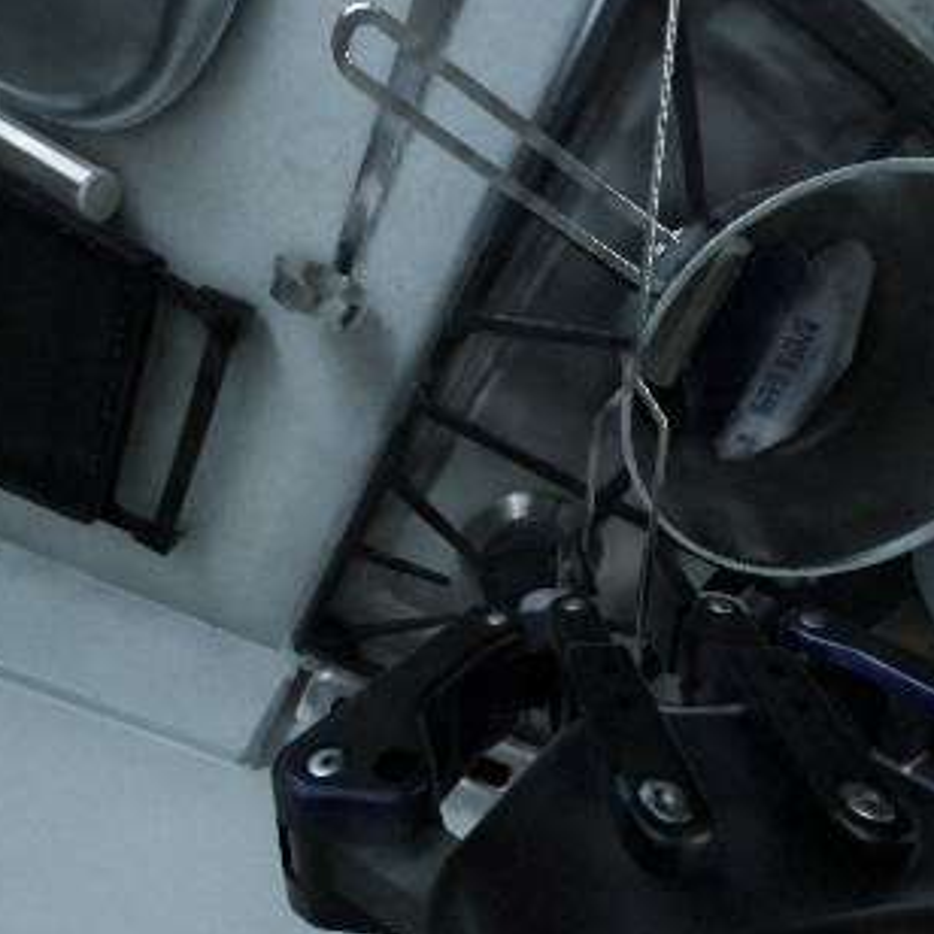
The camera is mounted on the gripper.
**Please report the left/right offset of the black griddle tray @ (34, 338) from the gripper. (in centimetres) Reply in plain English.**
I need to move sideways to line up with the black griddle tray @ (34, 338), and the move is 33.5 centimetres to the left.

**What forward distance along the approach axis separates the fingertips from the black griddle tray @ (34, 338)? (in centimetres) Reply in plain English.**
The remaining forward travel before the fingers are even with the black griddle tray @ (34, 338) is 22.6 centimetres.

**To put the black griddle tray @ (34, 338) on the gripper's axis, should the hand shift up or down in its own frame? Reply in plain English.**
To aim directly at the black griddle tray @ (34, 338), the end effector must shift, in its own frame, up.

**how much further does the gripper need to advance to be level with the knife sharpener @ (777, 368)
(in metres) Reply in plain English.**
Only counting the approach direction, the knife sharpener @ (777, 368) is forward of the fingertip plane by 0.149 metres.

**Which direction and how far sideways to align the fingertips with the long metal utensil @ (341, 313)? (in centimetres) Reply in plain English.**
The left/right displacement of the long metal utensil @ (341, 313) relative to the tool tip is 12.4 centimetres to the left.

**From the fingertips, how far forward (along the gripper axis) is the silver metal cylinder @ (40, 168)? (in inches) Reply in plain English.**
Depth-wise, along the approach, the silver metal cylinder @ (40, 168) lies in front of the fingers by 7.8 inches.

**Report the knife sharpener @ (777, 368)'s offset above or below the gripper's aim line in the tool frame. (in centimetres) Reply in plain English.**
In the end effector's frame, the vertical correction needed to align with the knife sharpener @ (777, 368) is 4.9 centimetres up.

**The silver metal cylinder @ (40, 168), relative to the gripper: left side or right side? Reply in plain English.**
To center on the silver metal cylinder @ (40, 168), the arm must translate left.

